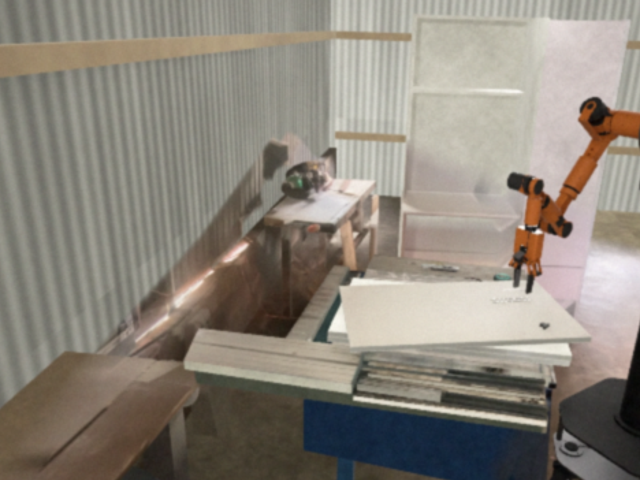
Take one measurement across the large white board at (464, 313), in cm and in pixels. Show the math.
True span ≈ 71.1 cm
Endpoints: (344, 319), (564, 309)
Span in the image = √((564 − 344)² + (319 − 309)²) = 220 px
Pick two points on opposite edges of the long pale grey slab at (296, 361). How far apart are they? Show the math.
True span ≈ 49.5 cm
Endpoints: (190, 346), (359, 371)
Span in the image = √((359 − 190)² + (371 − 346)²) = 171 px
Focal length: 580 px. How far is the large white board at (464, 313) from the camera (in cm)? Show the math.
Depth = focal length × true span ÷ span in the image = 580 × 71.1 ÷ 220 = 187.4 cm
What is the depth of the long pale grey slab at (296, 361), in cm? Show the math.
Depth = focal length × true span ÷ span in the image = 580 × 49.5 ÷ 171 = 167.9 cm
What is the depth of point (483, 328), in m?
1.73
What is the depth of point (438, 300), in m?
1.90
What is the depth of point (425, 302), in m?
1.88
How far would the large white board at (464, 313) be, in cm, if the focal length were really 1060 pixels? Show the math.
Depth = focal length × true span ÷ span in the image = 1060 × 71.1 ÷ 220 = 342.6 cm
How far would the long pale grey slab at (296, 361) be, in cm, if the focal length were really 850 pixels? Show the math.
Depth = focal length × true span ÷ span in the image = 850 × 49.5 ÷ 171 = 246.1 cm
